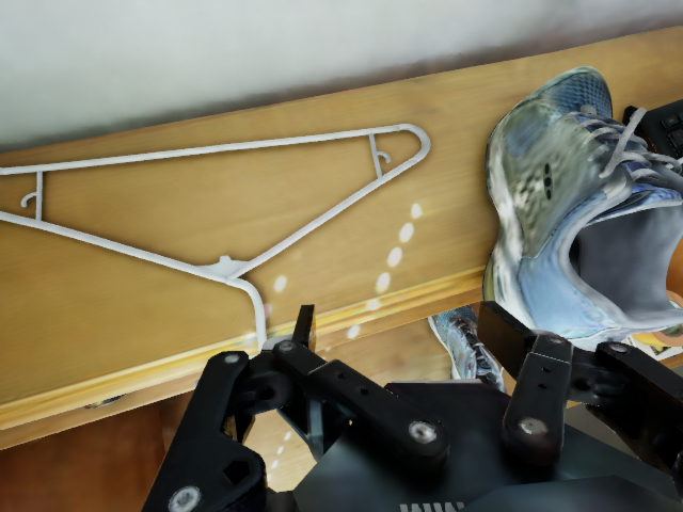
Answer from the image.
Depth to the white clothes hanger near (231, 274), please. [cm] ~25.8 centimeters
How far back from the lens is the point at (628, 257) in cm? ~22.4 centimeters
Estimate how far from the lens the point at (396, 418) is. [cm] ~7.2 centimeters
The point at (529, 224) and the point at (470, 292): which is further from the camera? the point at (470, 292)
depth from camera for the point at (558, 410)
[cm] ~7.5 centimeters
distance from the white clothes hanger near (231, 274) to the point at (558, 410) in cm? ~23.6 centimeters
